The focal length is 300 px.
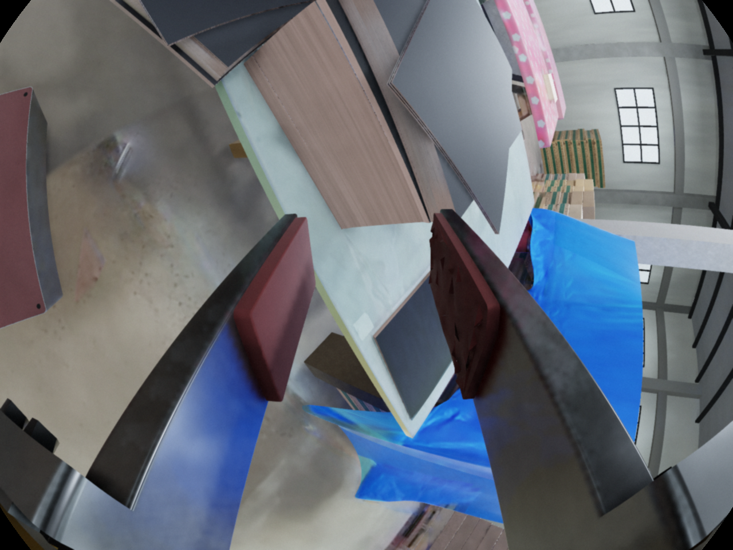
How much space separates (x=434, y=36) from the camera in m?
0.233

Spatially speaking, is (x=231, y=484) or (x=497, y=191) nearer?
(x=231, y=484)

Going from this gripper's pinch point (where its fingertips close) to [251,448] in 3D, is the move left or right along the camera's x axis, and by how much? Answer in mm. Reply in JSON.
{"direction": "left", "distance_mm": 20}

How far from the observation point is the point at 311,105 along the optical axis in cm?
27.4

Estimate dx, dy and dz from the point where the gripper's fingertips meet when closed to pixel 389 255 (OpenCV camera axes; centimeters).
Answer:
(3.5, -2.5, 39.5)

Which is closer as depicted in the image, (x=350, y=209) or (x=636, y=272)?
(x=350, y=209)

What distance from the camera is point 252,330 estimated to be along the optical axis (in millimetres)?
41

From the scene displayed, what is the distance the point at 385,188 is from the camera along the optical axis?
30.8 cm

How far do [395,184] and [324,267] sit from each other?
0.146 meters

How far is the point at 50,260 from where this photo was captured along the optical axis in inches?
20.19

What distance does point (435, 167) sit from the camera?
0.859 ft

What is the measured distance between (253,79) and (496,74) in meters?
0.358

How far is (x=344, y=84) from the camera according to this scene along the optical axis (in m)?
0.238

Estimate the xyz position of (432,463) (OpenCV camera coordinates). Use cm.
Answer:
(28.8, 82.6, 111.3)

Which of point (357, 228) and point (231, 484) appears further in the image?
point (357, 228)

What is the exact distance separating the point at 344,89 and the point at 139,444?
0.959ft

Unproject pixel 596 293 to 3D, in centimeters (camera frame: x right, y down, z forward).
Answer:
(106.6, 8.6, 109.6)

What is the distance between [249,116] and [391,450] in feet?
4.567

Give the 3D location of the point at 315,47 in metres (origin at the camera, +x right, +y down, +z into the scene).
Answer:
(-0.048, -0.211, 0.219)

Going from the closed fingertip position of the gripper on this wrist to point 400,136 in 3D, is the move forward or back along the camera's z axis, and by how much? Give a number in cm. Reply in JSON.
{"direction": "forward", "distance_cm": 18.0}

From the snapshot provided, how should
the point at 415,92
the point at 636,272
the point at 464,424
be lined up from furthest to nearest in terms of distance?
the point at 636,272 > the point at 464,424 > the point at 415,92

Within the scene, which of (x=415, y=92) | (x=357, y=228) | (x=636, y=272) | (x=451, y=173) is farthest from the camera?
(x=636, y=272)

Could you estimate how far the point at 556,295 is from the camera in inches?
48.36

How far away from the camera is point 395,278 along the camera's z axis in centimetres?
49.4

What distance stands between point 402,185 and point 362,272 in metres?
0.172

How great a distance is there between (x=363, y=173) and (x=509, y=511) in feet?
1.034

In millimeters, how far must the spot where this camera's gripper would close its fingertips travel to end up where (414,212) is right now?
243
